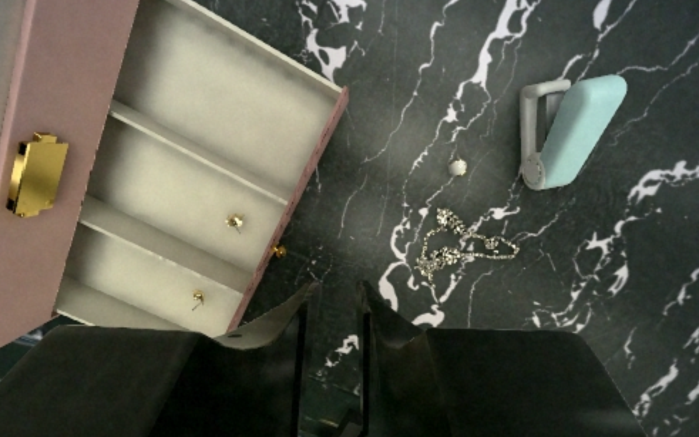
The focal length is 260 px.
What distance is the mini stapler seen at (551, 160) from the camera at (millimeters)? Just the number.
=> 155
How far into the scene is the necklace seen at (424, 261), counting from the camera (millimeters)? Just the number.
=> 199
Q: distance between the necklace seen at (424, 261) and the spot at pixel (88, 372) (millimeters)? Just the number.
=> 192
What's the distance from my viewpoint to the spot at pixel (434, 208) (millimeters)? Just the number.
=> 194
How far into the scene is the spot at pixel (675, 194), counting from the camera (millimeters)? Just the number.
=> 190
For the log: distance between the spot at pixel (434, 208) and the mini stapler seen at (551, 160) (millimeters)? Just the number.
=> 75
